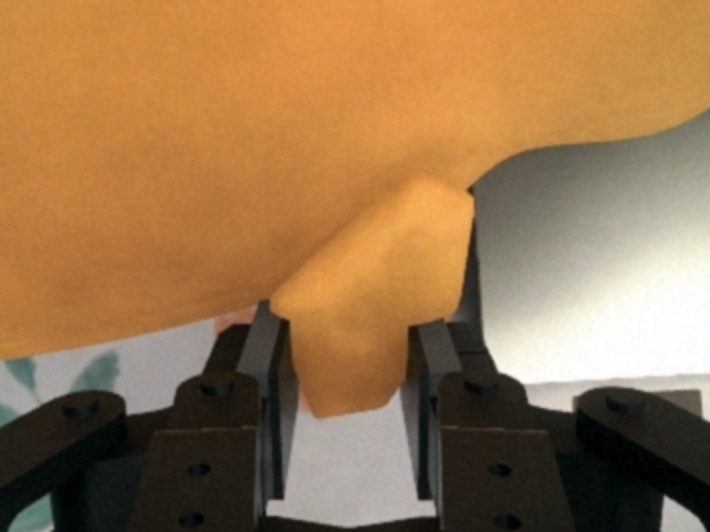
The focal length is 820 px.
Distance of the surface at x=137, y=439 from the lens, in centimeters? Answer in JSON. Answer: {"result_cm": 11.3}
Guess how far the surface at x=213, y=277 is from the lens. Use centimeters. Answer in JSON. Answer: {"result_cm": 15.3}
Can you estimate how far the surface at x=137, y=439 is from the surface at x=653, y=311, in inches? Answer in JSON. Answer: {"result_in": 7.4}
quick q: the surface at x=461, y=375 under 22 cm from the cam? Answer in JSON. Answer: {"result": true}
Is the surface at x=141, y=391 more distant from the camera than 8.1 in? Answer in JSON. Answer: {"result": true}
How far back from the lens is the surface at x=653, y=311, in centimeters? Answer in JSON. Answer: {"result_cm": 25.6}
